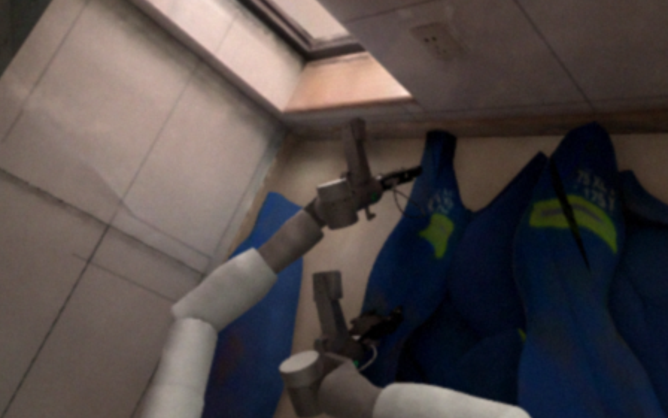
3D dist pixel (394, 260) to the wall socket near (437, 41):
17.1 inches
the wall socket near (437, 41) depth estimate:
40.8 inches
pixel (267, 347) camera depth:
52.9 inches
